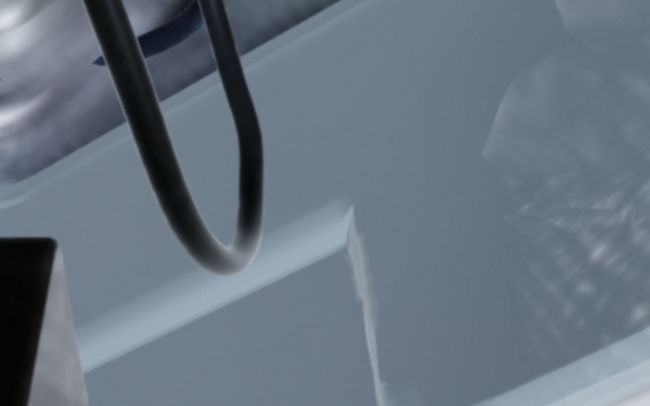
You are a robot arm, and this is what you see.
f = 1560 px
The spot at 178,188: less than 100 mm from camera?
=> No
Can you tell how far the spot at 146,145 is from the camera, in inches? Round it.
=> About 9 in
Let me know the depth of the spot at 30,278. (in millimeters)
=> About 96 mm
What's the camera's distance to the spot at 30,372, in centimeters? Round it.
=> About 9 cm
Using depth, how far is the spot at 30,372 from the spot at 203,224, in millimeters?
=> About 151 mm
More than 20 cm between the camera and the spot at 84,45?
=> Yes
